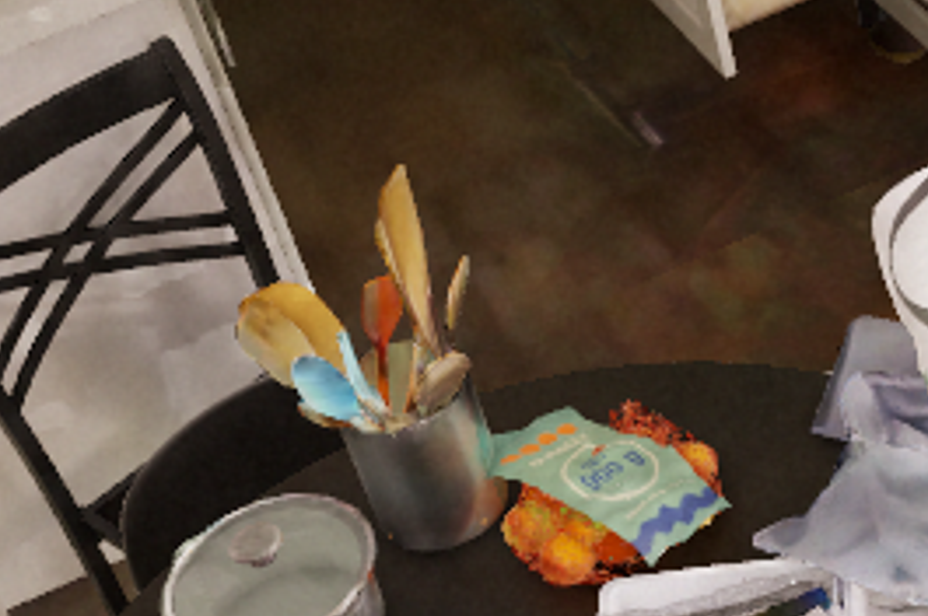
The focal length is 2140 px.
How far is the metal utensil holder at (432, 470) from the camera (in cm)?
207.6
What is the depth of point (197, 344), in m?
3.120
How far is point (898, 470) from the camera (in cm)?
192.5
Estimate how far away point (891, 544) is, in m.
1.857
